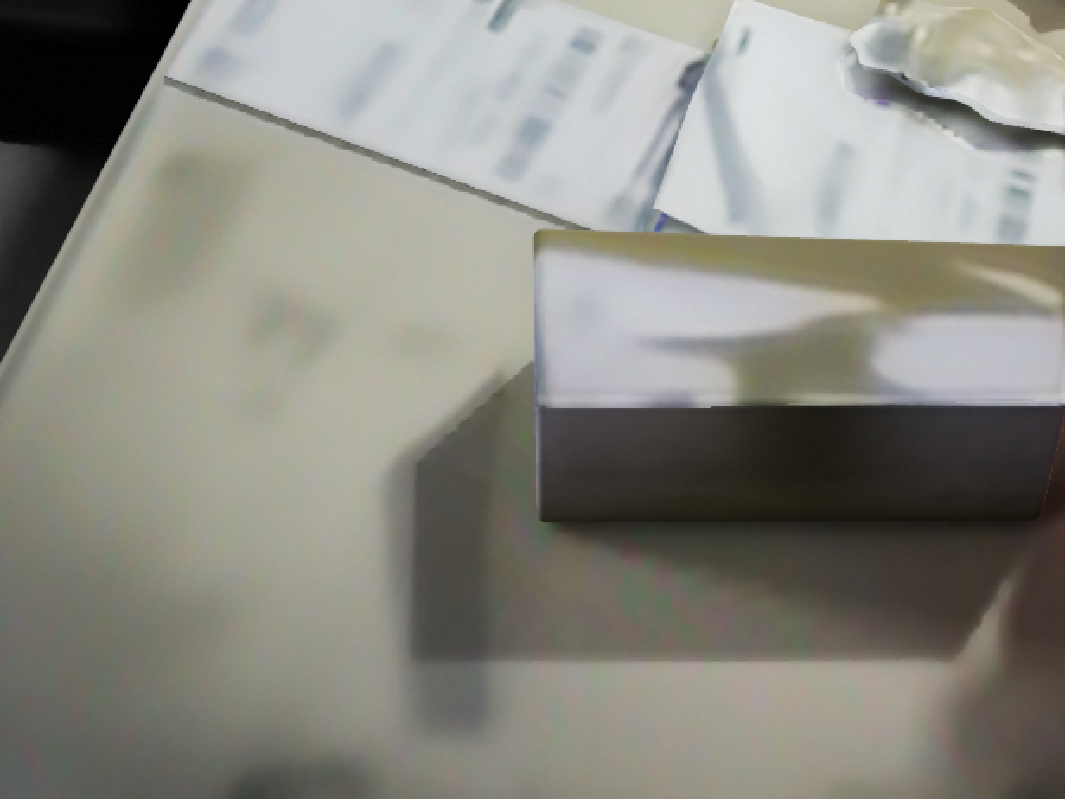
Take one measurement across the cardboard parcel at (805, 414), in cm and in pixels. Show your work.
Actual span ≈ 7.7 cm
Opposite edges: (805, 237), (805, 521)
Span in the image = 521 − 237 = 284 px
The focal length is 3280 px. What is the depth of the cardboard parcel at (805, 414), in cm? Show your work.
Depth = focal length × actual span / span in the image = 3280 × 7.7 / 284 = 88.9 cm
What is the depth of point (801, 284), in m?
0.854
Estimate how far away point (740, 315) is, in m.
0.848
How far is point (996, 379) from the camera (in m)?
0.836
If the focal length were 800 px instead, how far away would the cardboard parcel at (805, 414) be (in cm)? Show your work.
Depth = focal length × actual span / span in the image = 800 × 7.7 / 284 = 21.7 cm
